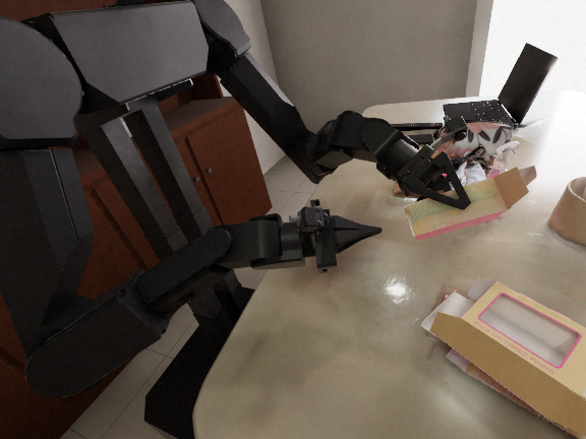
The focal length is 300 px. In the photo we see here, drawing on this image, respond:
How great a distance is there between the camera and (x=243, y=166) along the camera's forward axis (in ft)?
6.80

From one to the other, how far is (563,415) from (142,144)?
0.82m

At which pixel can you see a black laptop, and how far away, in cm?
(532, 64), 100.6 cm

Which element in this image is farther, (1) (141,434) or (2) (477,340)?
(1) (141,434)

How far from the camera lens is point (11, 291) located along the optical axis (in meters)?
0.40

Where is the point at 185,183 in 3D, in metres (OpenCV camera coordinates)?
(-0.259, -0.089, 0.739)

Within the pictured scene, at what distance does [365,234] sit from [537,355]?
0.24 metres

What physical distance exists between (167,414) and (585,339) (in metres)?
1.17

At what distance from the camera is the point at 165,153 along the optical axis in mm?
680

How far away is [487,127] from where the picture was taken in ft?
2.76

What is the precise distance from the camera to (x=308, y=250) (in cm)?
42.7

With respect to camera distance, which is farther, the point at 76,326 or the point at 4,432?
the point at 4,432

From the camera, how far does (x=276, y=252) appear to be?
43.3cm

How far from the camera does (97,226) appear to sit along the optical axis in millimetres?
1309

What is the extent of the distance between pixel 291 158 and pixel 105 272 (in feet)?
3.57

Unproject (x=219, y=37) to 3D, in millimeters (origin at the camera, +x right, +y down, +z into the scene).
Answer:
(-143, -359, 591)

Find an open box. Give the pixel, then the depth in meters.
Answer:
(483, 203), 0.375 meters

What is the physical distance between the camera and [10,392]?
113.1 centimetres
